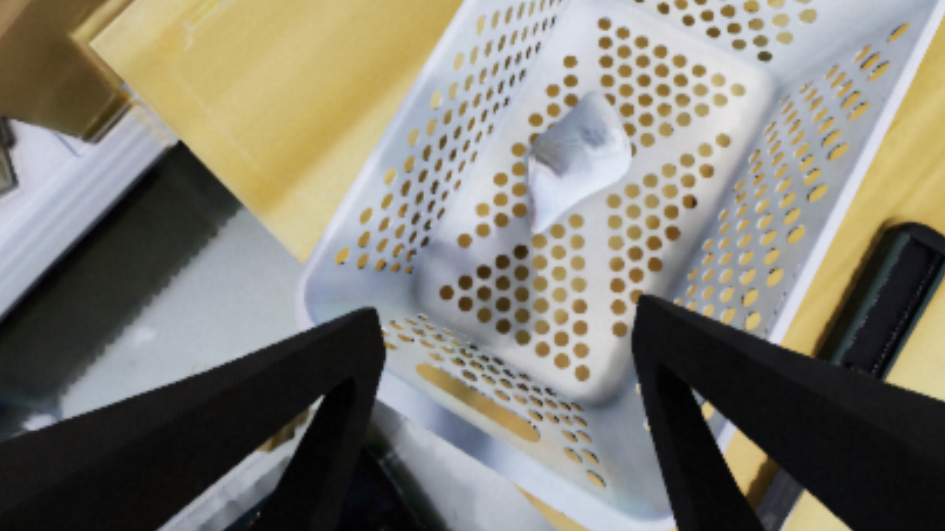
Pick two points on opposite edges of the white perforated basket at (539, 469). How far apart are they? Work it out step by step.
Actual span ≈ 18.0 cm
Edges: (439, 41), (820, 261)
Apparent span = √((820 - 439)² + (261 - 41)²) = 440 px
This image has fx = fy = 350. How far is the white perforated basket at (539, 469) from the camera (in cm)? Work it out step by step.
Depth = focal length × actual span / apparent span = 350 × 18.0 / 440 = 14.3 cm
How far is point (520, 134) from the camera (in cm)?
23.4
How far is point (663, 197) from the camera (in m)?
0.227
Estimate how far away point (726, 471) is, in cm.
5.6
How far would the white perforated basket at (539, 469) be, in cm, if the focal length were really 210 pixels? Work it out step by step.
Depth = focal length × actual span / apparent span = 210 × 18.0 / 440 = 8.6 cm
